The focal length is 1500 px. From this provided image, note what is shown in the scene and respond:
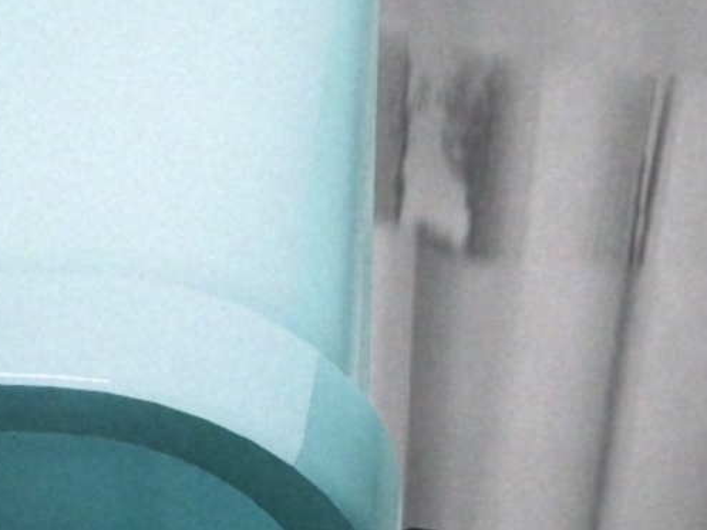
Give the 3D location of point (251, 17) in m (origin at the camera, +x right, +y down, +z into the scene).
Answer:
(-0.009, -0.021, 0.124)

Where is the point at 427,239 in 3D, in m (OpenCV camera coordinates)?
(0.025, -0.009, 0.509)

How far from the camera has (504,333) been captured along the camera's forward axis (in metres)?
0.49

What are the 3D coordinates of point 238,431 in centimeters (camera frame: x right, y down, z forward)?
(-0.6, 0.9, 8.3)

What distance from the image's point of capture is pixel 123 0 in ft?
0.41

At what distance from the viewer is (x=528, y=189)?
482 mm

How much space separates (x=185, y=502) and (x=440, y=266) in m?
0.26

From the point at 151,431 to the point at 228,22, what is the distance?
0.05m

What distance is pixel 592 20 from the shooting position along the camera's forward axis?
0.48 meters

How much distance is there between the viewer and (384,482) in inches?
3.62

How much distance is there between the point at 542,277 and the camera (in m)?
0.49

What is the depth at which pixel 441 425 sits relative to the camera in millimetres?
502

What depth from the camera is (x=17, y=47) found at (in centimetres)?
12.0

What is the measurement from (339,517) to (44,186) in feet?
0.11

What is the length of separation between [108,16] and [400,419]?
0.42 m

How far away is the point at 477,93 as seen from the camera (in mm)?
477
